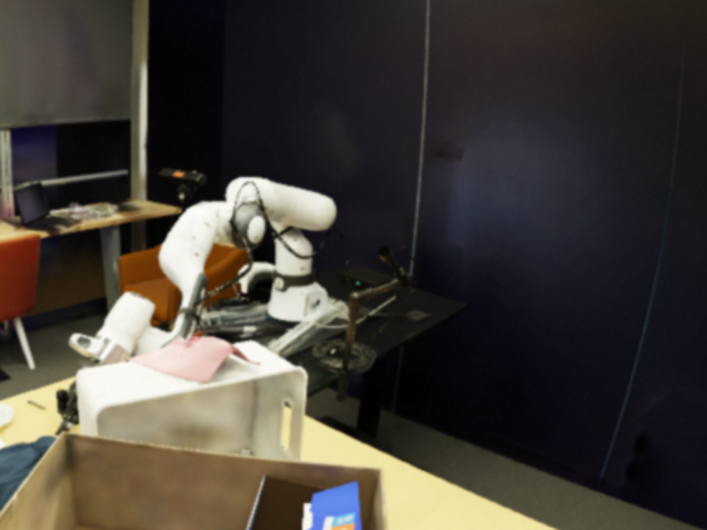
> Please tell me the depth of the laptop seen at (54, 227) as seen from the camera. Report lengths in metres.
Estimated at 2.84 metres.
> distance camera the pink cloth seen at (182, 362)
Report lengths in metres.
The camera is 0.99 metres from the pink cloth seen at (182, 362).
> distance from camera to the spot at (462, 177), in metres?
It's roughly 2.56 metres from the lens.
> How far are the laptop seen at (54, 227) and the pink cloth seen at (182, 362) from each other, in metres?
Straight line: 2.23 metres.
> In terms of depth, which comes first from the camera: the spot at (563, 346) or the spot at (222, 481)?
Going with the spot at (222, 481).
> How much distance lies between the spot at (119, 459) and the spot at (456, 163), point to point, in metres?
Just about 2.03 metres.
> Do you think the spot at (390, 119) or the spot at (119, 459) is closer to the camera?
The spot at (119, 459) is the nearer one.
